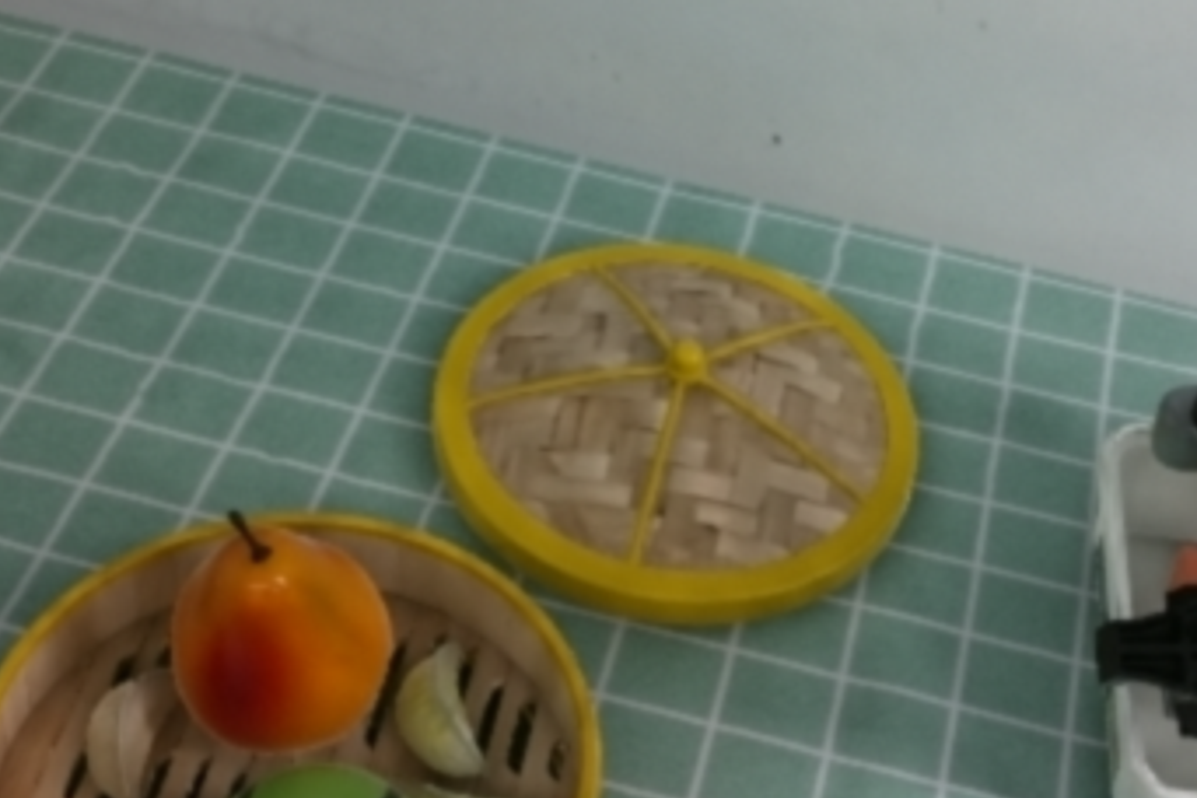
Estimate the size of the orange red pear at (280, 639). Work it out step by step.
Actual size ≈ 7.8 cm
Edge pixels: (228, 745), (328, 544)
Size in the image = sqrt((328 - 228)^2 + (745 - 544)^2) = 225 px
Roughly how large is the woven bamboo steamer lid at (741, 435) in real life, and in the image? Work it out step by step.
Actual size ≈ 21.5 cm
Edge pixels: (434, 435), (916, 435)
Size in the image = 916 - 434 = 482 px
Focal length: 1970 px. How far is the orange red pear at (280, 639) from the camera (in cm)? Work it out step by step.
Depth = focal length * actual size / size in the image = 1970 * 7.8 / 225 = 68.3 cm
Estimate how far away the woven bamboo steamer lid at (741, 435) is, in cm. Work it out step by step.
Depth = focal length * actual size / size in the image = 1970 * 21.5 / 482 = 87.9 cm
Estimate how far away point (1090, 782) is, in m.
0.79
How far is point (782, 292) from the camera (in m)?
0.94
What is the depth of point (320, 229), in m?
0.96
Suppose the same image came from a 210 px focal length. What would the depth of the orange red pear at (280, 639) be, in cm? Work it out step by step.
Depth = focal length * actual size / size in the image = 210 * 7.8 / 225 = 7.3 cm
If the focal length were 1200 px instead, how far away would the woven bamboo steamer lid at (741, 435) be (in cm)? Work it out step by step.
Depth = focal length * actual size / size in the image = 1200 * 21.5 / 482 = 53.5 cm
